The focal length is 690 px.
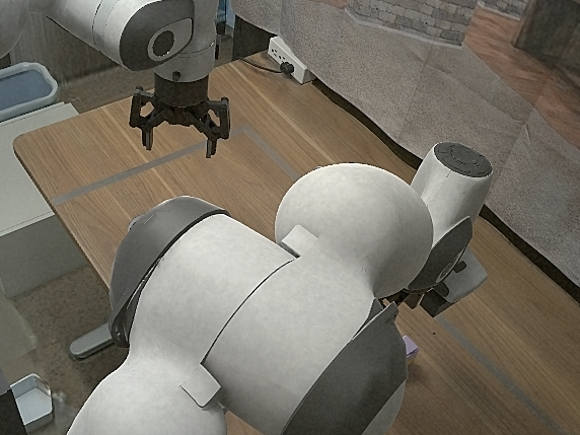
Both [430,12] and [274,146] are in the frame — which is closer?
[430,12]

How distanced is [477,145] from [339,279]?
0.95 meters

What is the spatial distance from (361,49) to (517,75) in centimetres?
36.8

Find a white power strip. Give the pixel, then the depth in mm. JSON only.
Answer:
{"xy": [277, 55], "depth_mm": 1709}

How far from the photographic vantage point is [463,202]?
0.81 meters

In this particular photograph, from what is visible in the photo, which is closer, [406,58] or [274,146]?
[406,58]

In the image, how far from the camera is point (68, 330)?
2118mm

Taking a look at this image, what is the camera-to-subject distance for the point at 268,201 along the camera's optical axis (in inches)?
55.49

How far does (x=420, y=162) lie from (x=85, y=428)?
121.2 centimetres

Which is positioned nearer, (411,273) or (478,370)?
(411,273)

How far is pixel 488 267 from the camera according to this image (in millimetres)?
1373

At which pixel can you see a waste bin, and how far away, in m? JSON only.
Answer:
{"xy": [35, 93], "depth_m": 2.540}

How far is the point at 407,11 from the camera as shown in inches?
53.22

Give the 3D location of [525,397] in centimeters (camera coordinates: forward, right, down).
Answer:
(119.1, 38.6, 29.9)

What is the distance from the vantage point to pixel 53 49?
8.895 feet

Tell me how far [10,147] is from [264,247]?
6.469 ft

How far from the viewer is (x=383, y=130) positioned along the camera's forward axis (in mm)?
1511

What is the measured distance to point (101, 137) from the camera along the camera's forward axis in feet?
4.82

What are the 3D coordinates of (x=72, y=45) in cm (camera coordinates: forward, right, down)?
(275.6, -88.0, -69.9)
